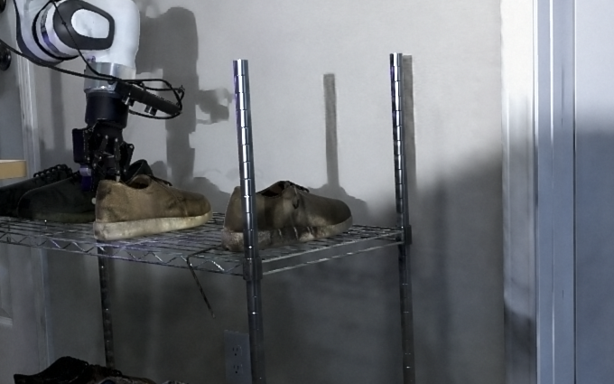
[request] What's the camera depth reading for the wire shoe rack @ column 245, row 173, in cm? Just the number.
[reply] 161
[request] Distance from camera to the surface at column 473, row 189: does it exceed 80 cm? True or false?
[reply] True
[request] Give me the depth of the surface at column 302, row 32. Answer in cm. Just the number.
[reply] 210
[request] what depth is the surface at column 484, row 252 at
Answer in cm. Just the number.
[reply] 187
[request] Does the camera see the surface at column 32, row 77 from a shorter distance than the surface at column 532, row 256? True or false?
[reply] False
